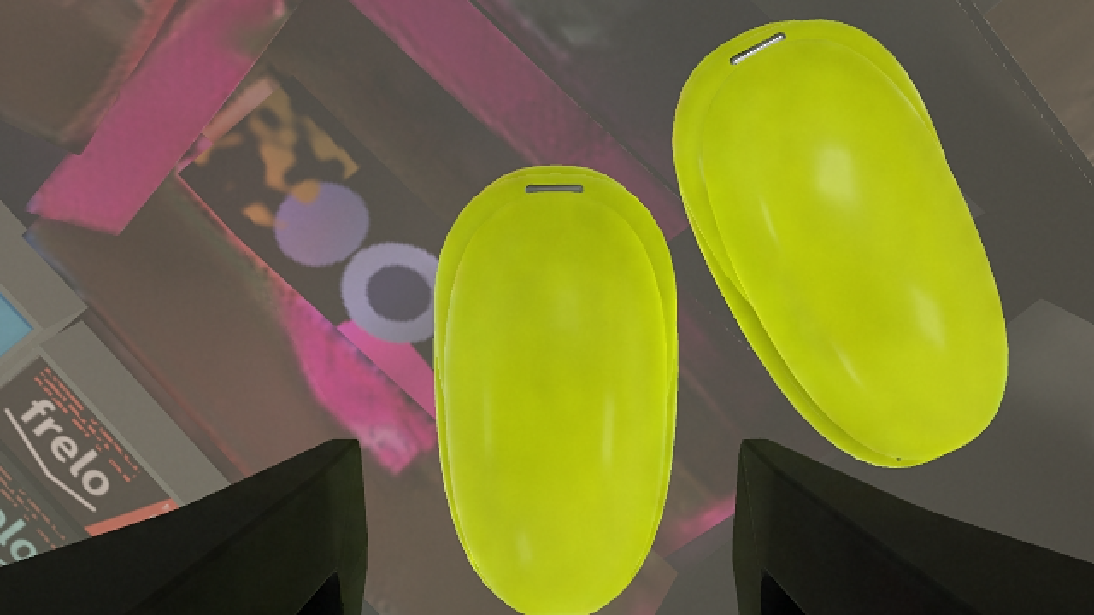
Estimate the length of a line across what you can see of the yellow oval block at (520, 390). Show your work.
True size ≈ 3.1 cm
Edge pixels: (434, 390), (676, 390)
Size in the image = 676 - 434 = 242 px
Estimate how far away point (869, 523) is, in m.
0.078
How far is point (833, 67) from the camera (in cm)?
12.8
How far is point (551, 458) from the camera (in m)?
0.132
